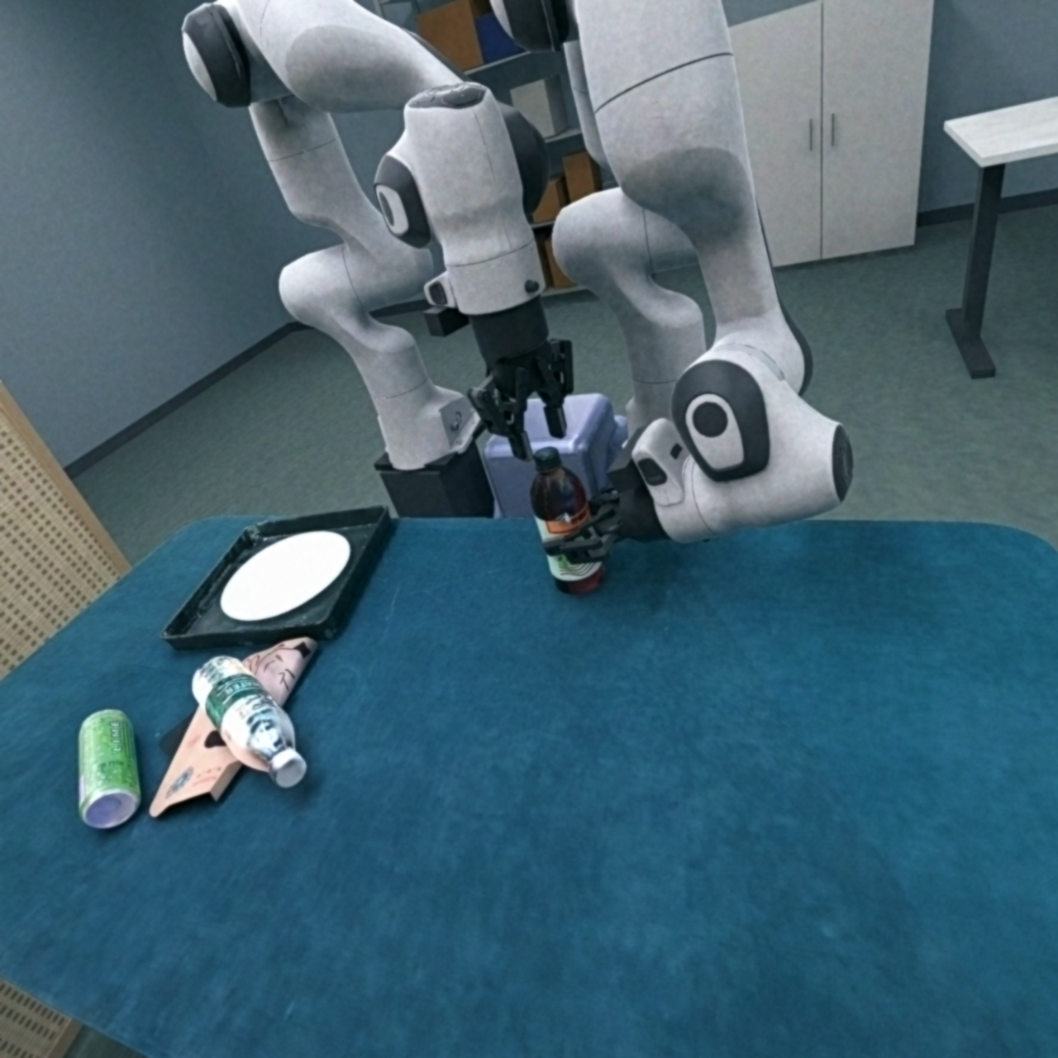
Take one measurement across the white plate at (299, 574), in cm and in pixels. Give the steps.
True size ≈ 20.5 cm
Opposite edges: (224, 611), (345, 539)
Size in pixels = √((345 - 224)² + (611 - 539)²) = 141 px
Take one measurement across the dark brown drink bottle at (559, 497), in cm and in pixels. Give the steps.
True size ≈ 6.6 cm
Opposite edges: (530, 505), (585, 491)
Size in pixels = √((585 - 530)² + (505 - 491)²) = 57 px
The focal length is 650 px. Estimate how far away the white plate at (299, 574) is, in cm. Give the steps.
Depth = focal length × true size / size in pixels = 650 × 20.5 / 141 = 94.5 cm
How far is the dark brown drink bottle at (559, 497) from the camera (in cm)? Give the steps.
Depth = focal length × true size / size in pixels = 650 × 6.6 / 57 = 75.3 cm
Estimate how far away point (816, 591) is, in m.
0.72
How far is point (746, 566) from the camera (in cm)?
78.1
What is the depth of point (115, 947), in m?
0.59
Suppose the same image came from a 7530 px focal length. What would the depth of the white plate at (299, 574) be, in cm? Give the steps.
Depth = focal length × true size / size in pixels = 7530 × 20.5 / 141 = 1094.8 cm
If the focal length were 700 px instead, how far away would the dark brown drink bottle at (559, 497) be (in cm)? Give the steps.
Depth = focal length × true size / size in pixels = 700 × 6.6 / 57 = 81.1 cm
